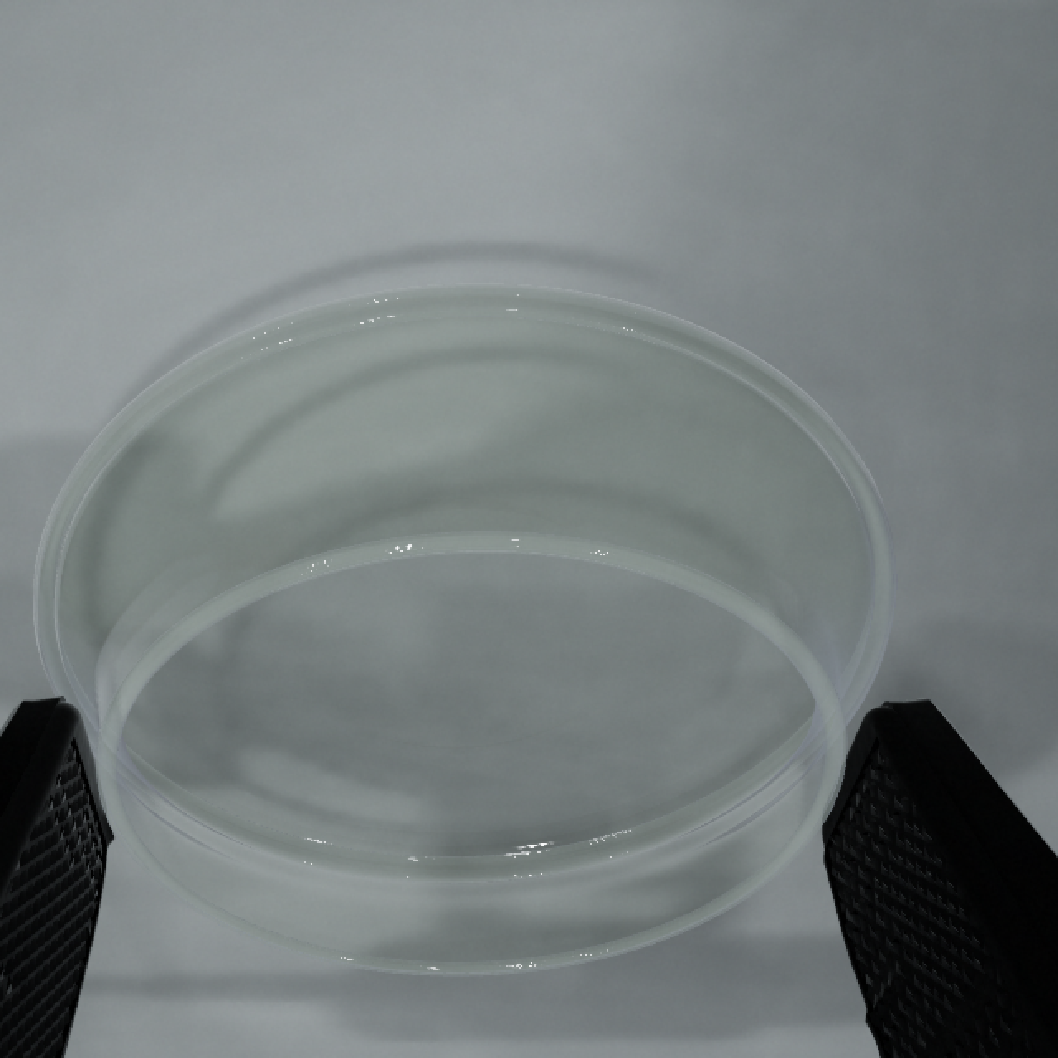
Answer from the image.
<question>How wide does the clear shallow disc at pixel column 344, row 652 measure?
(a) 5.6 cm
(b) 8.4 cm</question>
<answer>(b) 8.4 cm</answer>
<question>camera to the clear shallow disc at pixel column 344, row 652 distance pls
(a) 12.6 cm
(b) 23.8 cm</question>
<answer>(a) 12.6 cm</answer>
